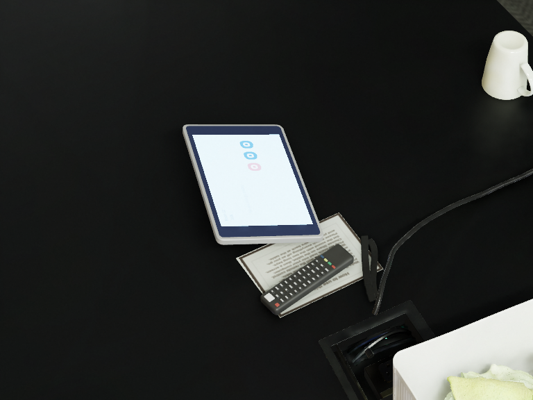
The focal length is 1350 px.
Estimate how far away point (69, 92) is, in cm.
247.4
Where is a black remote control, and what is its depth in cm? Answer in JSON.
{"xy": [299, 280], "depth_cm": 214.0}
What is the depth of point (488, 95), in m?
2.440
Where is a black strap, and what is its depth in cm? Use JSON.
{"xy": [372, 271], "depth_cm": 216.9}
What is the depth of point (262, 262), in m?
2.192
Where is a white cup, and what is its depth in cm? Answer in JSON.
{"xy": [506, 71], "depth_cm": 239.0}
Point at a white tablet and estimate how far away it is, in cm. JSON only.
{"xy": [228, 168], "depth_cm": 224.8}
